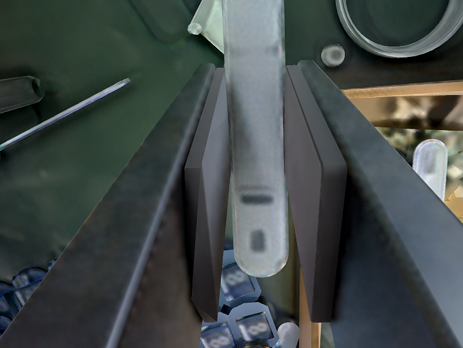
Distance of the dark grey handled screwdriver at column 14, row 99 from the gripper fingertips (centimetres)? 12.6 centimetres
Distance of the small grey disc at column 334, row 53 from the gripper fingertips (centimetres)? 9.2 centimetres
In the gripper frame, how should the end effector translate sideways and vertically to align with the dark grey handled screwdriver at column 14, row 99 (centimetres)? left: 10.6 centimetres and down: 1.7 centimetres
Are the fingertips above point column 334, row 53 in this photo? no
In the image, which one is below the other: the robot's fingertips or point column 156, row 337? point column 156, row 337
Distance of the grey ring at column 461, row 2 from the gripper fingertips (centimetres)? 12.8 centimetres
